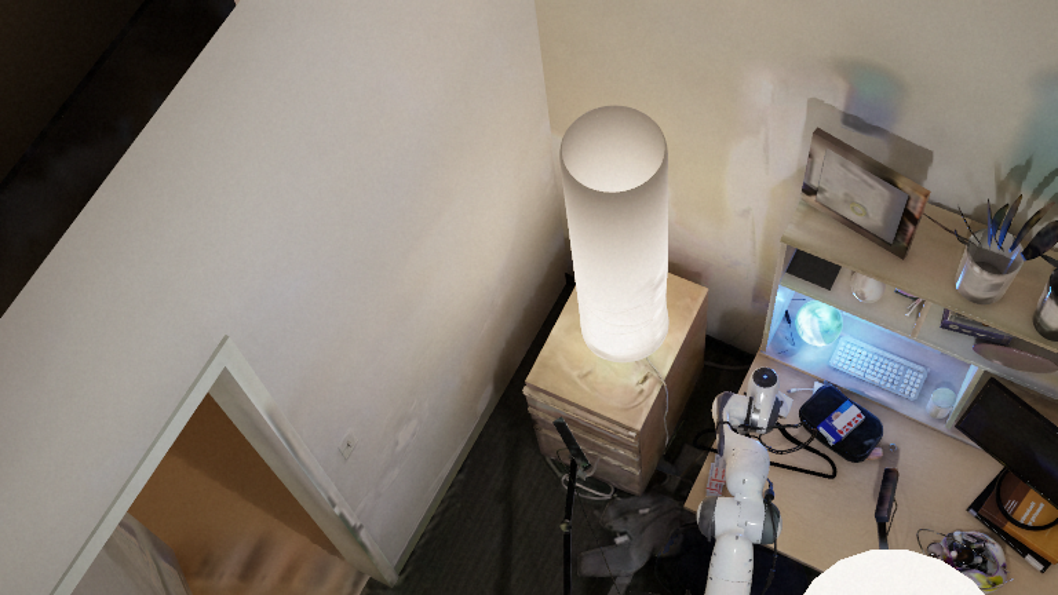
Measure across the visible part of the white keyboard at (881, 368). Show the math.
Actual size ≈ 27.9 cm
Endpoints: (836, 349), (922, 386)
Size in pixels = √((922 − 836)² + (386 − 349)²) = 94 px
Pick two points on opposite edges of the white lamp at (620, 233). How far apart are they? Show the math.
Actual size ≈ 26.2 cm
Endpoints: (569, 233), (668, 233)
Size in pixels = 668 − 569 = 99 px
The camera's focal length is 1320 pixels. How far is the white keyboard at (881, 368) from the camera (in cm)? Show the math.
Distance = focal length × actual size ÷ size in pixels = 1320 × 27.9 ÷ 94 = 391.8 cm
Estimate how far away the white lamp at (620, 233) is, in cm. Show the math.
Distance = focal length × actual size ÷ size in pixels = 1320 × 26.2 ÷ 99 = 349.3 cm
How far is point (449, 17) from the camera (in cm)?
317.7
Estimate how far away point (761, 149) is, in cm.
370.2
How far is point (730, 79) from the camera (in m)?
3.49
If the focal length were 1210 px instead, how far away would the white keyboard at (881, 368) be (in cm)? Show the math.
Distance = focal length × actual size ÷ size in pixels = 1210 × 27.9 ÷ 94 = 359.1 cm
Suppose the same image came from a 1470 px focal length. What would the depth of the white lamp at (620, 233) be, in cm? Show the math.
Distance = focal length × actual size ÷ size in pixels = 1470 × 26.2 ÷ 99 = 389.0 cm
